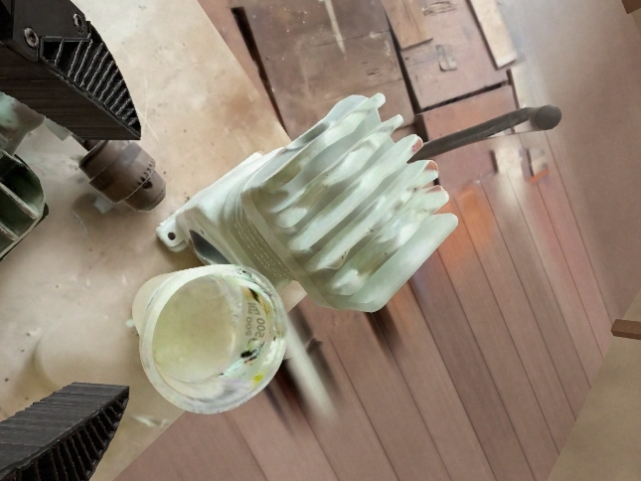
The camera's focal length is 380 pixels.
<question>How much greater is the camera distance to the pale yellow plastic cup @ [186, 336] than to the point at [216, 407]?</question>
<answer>3.6 centimetres</answer>
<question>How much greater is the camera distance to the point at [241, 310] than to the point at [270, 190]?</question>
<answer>10.0 centimetres</answer>
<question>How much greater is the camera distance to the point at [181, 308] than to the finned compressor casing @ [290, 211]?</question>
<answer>8.4 centimetres</answer>
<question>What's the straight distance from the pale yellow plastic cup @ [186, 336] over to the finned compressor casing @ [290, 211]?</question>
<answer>14.5 centimetres</answer>
